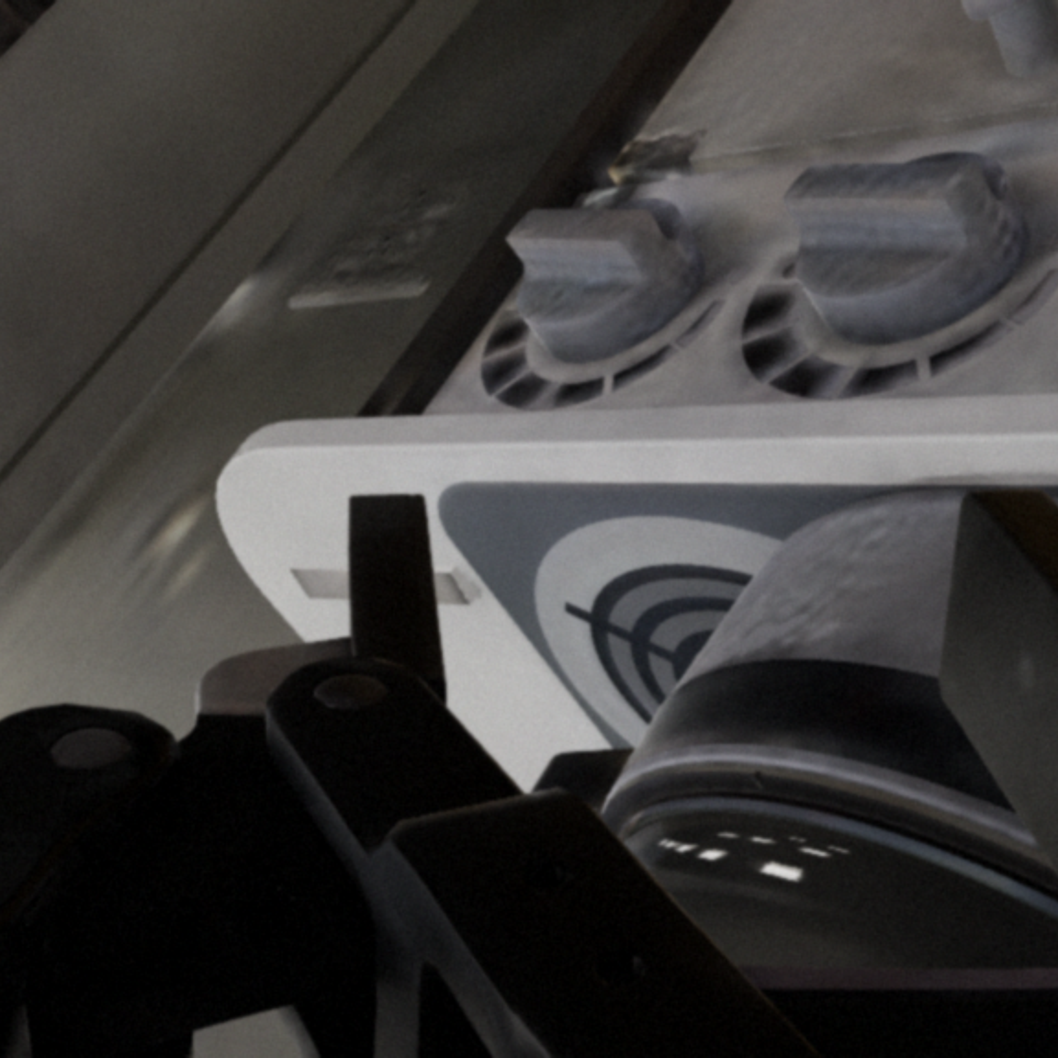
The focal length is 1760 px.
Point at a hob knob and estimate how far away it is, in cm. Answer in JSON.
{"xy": [577, 285], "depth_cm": 37.0}
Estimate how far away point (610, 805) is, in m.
0.280
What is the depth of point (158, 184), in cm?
75.9
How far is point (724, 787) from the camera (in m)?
0.251
